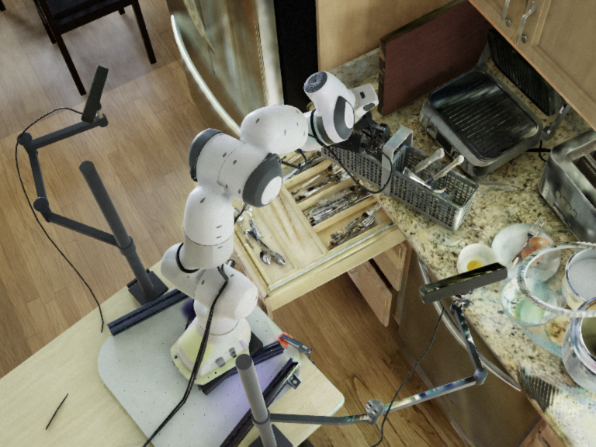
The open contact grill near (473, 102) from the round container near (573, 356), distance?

0.84 m

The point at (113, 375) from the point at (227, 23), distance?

1.09 m

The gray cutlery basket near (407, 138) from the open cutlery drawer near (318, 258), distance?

0.43 m

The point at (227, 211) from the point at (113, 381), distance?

0.76 m

